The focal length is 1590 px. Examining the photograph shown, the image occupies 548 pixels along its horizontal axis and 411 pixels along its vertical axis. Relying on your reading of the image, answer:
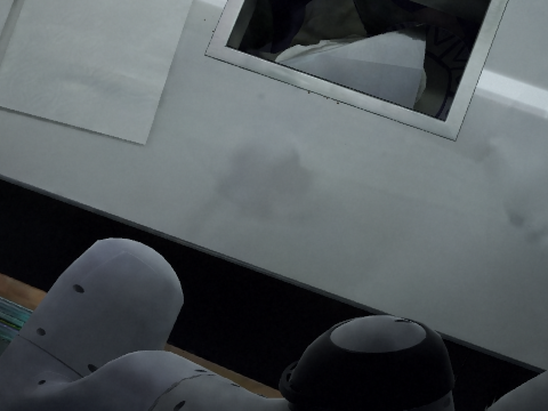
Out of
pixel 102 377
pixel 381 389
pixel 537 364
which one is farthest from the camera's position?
pixel 537 364

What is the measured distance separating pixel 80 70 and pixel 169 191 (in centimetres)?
17.1

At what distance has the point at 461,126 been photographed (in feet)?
5.61

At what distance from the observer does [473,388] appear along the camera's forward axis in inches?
74.99

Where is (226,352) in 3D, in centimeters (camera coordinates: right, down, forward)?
(-6.9, 21.3, 230.4)

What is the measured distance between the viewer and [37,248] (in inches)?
82.71

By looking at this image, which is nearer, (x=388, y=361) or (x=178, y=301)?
(x=388, y=361)

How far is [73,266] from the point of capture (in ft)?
4.45

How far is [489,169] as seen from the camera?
1695 millimetres

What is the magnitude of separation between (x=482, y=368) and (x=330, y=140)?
31.3cm

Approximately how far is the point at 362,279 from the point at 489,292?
0.13 m

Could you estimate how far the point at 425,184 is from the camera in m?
1.69

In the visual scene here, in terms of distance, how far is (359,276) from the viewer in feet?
5.47

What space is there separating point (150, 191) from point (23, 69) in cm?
20.0

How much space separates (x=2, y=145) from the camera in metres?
1.72

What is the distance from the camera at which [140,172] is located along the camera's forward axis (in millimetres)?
1704

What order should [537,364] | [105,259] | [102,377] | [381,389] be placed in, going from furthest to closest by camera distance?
[537,364] > [105,259] > [102,377] > [381,389]

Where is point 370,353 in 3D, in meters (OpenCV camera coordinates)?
(0.067, 0.102, 1.097)

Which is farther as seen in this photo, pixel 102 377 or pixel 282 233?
pixel 282 233

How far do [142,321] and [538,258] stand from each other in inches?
20.30

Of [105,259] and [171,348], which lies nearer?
[105,259]

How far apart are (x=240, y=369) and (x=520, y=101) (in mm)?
837

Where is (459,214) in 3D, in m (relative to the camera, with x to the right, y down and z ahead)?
(0.196, 0.009, 1.682)
